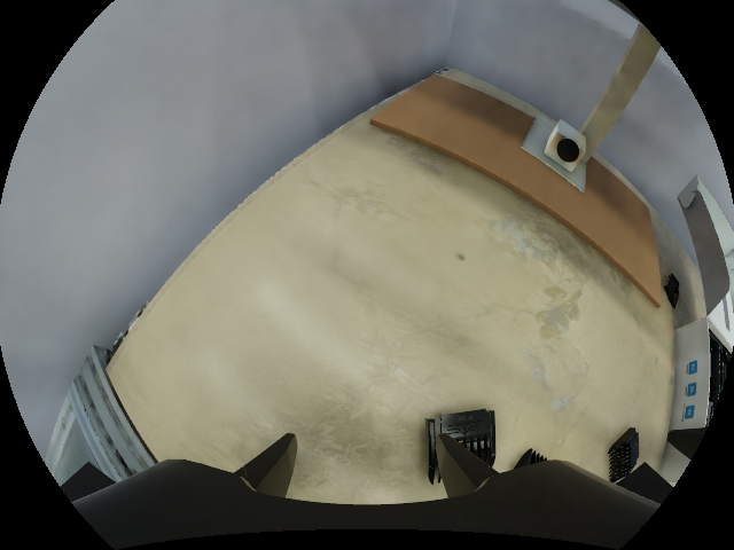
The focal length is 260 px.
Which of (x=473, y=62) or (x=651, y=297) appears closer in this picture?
(x=651, y=297)

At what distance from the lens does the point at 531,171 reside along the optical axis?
0.776 ft

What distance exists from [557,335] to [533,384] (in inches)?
1.95

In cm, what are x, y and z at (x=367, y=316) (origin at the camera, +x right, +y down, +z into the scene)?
(0.0, 2.9, 17.9)

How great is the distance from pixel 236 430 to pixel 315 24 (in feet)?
1.197

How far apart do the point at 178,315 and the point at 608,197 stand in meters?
0.518

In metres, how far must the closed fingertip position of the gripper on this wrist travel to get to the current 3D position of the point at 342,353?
0.071

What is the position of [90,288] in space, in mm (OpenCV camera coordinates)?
(-251, 12, 135)

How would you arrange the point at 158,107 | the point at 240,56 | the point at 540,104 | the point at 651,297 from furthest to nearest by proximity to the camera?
the point at 540,104
the point at 651,297
the point at 240,56
the point at 158,107

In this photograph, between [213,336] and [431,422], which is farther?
[213,336]

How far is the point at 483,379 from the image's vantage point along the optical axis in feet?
0.527

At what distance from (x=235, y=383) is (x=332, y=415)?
0.072m

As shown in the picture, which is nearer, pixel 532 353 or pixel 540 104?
pixel 532 353

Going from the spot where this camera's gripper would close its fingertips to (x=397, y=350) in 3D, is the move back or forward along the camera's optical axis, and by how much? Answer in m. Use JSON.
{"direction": "forward", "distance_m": 0.064}

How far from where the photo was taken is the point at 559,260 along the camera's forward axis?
0.201 metres

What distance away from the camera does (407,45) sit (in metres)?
0.288

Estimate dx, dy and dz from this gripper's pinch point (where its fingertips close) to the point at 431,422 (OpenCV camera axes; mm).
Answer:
(41, 11, 35)

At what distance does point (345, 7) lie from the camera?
0.170m

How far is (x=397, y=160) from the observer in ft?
0.795

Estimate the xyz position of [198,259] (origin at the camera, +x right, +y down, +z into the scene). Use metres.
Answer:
(-0.149, -0.014, 0.195)

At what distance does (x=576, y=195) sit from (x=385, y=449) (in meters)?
0.331

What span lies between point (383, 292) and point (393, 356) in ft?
0.154

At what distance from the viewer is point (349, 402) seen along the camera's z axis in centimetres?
15.5

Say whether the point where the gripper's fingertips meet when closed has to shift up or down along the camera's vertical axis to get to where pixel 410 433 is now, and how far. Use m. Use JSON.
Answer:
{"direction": "down", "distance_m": 0.023}

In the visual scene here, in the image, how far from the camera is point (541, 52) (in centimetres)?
25.8

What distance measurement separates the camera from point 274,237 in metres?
0.204

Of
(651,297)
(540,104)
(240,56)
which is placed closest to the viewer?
(240,56)
